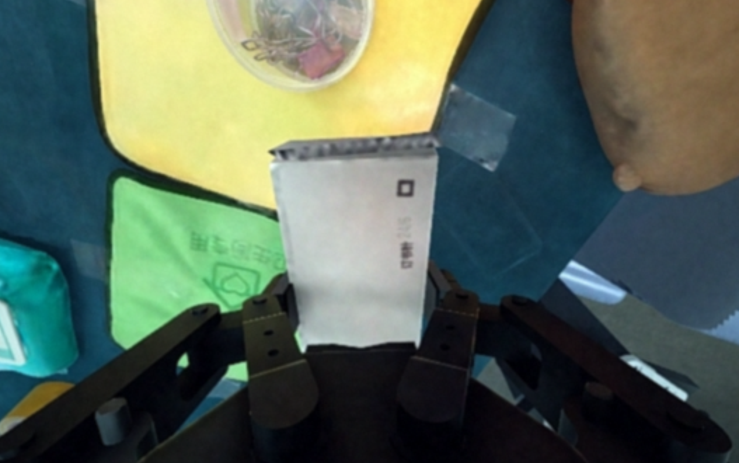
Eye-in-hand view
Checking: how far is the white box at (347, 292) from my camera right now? The white box at (347, 292) sits about 12.7 centimetres away.
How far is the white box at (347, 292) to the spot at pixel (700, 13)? Just about 22.8 centimetres.
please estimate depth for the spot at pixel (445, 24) Around 22.8 centimetres.
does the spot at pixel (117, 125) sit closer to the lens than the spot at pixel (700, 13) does no
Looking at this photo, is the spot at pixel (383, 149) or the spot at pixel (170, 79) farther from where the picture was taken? Looks like the spot at pixel (170, 79).
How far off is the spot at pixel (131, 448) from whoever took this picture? 6.2 centimetres.
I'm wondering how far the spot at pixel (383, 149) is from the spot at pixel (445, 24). I'd say 19.7 centimetres.
